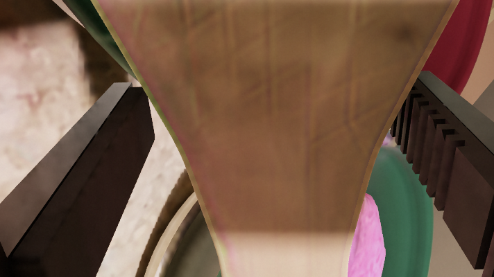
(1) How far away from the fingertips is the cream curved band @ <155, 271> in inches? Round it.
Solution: 12
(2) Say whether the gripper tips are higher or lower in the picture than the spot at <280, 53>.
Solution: lower
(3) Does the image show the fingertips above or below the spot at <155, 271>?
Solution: above
